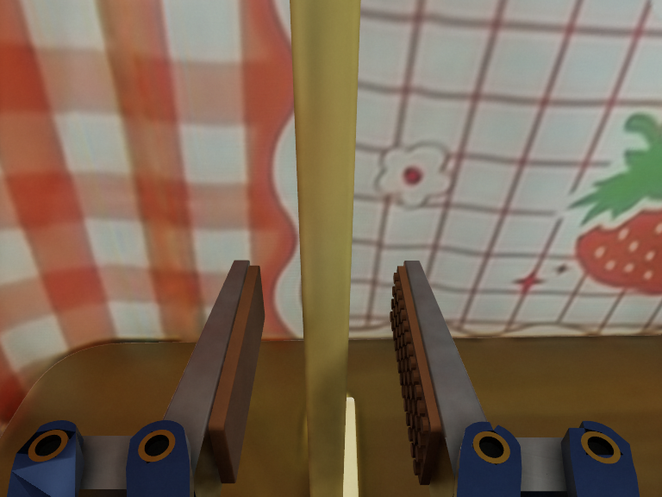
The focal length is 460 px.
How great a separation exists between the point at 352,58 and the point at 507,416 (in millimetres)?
306

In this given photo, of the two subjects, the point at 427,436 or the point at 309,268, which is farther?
the point at 309,268

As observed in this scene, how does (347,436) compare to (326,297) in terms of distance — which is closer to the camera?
(326,297)

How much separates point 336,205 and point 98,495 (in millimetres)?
71

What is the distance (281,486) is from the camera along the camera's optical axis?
28.3cm

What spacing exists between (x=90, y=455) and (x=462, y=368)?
0.073 metres

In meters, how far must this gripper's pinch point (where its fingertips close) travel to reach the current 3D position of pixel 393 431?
0.214

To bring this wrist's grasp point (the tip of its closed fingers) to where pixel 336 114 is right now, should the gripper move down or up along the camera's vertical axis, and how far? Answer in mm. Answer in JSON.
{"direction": "up", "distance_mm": 40}

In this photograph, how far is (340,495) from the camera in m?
0.178

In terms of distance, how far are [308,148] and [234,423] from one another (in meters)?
0.060

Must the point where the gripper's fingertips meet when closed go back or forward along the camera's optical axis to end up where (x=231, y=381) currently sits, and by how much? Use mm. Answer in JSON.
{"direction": "back", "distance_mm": 41}

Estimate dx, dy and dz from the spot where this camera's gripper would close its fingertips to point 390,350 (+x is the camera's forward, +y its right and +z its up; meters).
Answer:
(0.238, 0.050, -0.070)

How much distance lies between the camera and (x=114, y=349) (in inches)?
14.85

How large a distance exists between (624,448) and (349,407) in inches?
9.57

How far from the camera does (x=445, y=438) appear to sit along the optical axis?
84 millimetres

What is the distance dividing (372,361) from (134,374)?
0.609ft

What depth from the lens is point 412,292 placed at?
0.393ft

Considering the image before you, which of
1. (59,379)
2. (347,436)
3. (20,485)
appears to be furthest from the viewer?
(59,379)

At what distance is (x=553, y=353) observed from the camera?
373 mm

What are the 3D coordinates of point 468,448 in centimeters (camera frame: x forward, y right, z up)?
(7.8, 2.3, -3.4)

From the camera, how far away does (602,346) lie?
1.242 feet

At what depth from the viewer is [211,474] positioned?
0.090 meters

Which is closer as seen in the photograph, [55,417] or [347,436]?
[347,436]

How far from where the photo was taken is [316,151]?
98 millimetres

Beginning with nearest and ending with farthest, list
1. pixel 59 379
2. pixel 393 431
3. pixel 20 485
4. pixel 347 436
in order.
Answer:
1. pixel 20 485
2. pixel 347 436
3. pixel 393 431
4. pixel 59 379

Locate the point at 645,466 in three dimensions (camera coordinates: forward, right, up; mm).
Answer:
(293, 199, -138)

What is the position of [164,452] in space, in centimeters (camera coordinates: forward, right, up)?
(7.7, -2.8, -3.4)
